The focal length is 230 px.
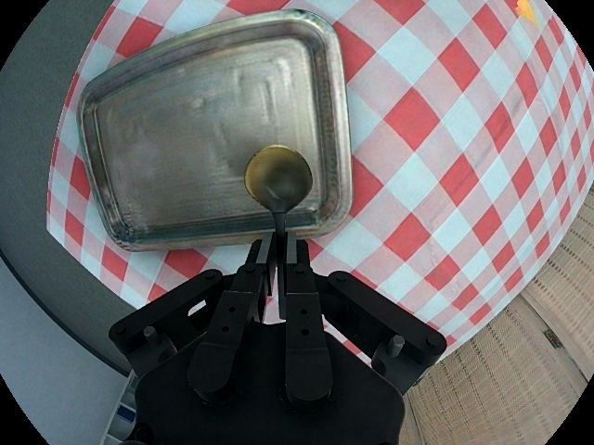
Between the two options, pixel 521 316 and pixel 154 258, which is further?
pixel 521 316

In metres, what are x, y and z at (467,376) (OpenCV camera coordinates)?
(0.403, 0.366, 0.348)

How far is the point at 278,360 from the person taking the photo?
0.062 m

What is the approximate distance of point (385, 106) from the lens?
158 millimetres

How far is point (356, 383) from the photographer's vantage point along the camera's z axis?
0.053 metres

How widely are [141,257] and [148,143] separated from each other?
0.423ft

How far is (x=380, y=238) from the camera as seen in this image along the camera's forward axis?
0.677 feet

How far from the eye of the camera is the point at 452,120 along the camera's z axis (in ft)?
0.519

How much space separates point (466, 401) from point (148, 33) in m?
0.814

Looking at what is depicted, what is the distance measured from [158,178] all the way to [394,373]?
216 millimetres

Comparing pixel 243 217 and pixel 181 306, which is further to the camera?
pixel 243 217

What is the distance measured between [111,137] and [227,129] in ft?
0.406

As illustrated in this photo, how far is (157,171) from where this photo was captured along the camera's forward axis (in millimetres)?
176

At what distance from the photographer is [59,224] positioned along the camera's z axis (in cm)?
20.0

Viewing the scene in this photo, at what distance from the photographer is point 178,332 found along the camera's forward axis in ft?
0.262

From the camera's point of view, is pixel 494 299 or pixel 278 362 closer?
pixel 278 362

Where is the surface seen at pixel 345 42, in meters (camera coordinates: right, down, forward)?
(0.037, -0.138, 0.135)
